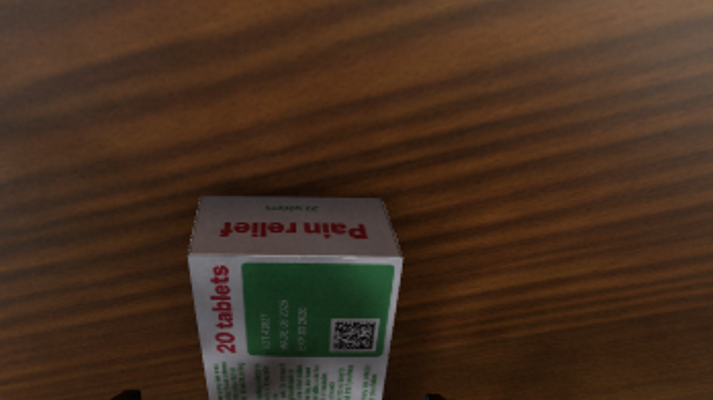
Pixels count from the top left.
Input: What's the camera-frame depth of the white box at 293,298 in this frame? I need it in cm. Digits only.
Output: 11.7
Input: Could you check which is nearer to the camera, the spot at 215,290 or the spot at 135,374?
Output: spot at 215,290
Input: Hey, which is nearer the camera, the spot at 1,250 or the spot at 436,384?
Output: spot at 1,250
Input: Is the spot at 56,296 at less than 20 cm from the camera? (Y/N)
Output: Y
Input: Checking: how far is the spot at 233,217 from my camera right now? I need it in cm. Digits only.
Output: 12.1
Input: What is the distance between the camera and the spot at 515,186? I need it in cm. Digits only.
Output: 13.6
